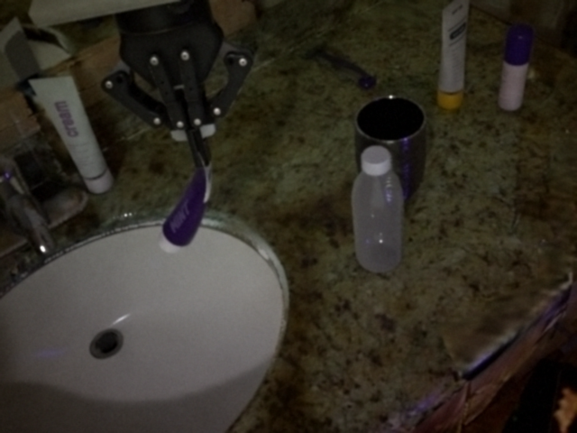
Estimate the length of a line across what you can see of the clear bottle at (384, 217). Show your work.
Real size ≈ 5.1 cm
Edge pixels: (353, 217), (403, 217)
Size in the image = 403 - 353 = 50 px
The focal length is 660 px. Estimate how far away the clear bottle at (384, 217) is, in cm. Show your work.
Depth = focal length × real size / size in the image = 660 × 5.1 / 50 = 67.3 cm
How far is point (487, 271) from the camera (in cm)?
72.0
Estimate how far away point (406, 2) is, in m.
1.089
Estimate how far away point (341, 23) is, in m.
1.103
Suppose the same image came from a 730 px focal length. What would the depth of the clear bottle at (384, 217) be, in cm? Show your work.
Depth = focal length × real size / size in the image = 730 × 5.1 / 50 = 74.5 cm
